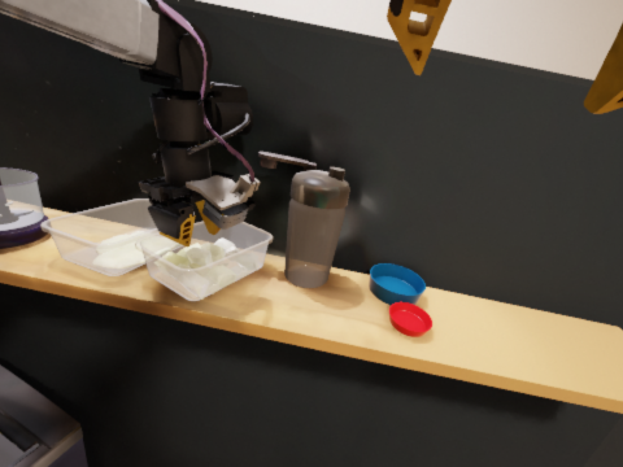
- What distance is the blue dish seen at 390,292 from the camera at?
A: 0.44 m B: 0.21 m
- A
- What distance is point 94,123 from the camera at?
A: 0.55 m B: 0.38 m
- A
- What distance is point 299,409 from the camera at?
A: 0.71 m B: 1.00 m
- A
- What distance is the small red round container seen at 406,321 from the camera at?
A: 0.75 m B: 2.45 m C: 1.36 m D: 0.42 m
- D
